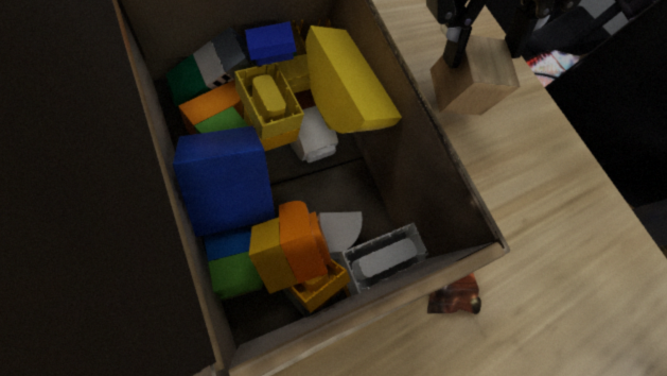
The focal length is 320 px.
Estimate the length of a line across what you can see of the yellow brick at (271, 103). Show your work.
Real size ≈ 4.1 cm
Edges: (244, 113), (294, 96)
Size in the image = sqrt((294 - 244)^2 + (113 - 96)^2) = 53 px
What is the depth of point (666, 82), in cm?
42.3
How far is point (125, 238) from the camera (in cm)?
10.6
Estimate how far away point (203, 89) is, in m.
0.246
